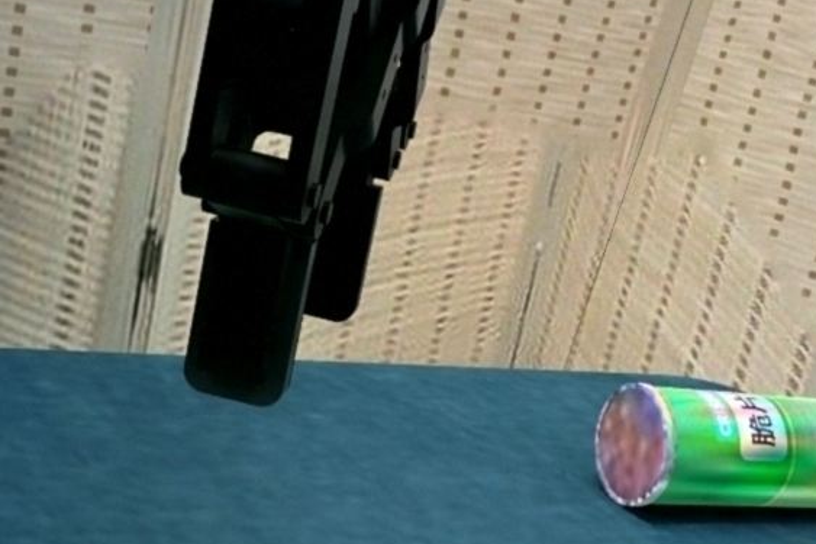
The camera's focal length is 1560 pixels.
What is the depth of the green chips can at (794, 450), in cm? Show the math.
Real size: about 6.6 cm
Edge pixels: (791, 507), (797, 397)
Apparent size = sqrt((797 - 791)^2 + (507 - 397)^2) = 110 px
Distance from the camera = focal length * real size / apparent size = 1560 * 6.6 / 110 = 93.6 cm
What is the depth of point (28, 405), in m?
0.822
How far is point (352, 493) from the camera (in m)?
0.808
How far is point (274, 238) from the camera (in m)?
0.319
